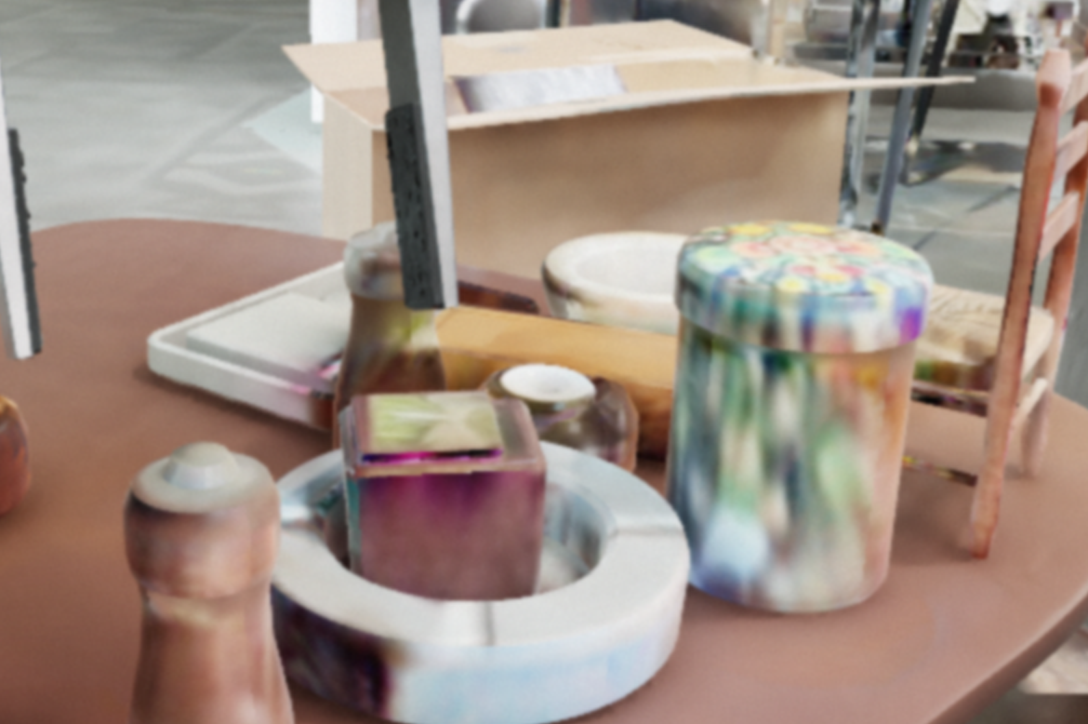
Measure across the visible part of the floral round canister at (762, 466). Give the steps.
True size ~ 8.5 cm
Edge pixels: (666, 456), (899, 481)
Size in pixels = sqrt((899 - 666)**2 + (481 - 456)**2) = 234 px
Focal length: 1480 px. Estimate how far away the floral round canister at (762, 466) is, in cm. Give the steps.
Depth = focal length * true size / size in pixels = 1480 * 8.5 / 234 = 53.8 cm
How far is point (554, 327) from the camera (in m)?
0.71
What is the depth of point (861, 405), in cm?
51.6
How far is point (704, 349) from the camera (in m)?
0.53
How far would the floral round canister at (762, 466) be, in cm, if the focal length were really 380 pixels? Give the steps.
Depth = focal length * true size / size in pixels = 380 * 8.5 / 234 = 13.8 cm
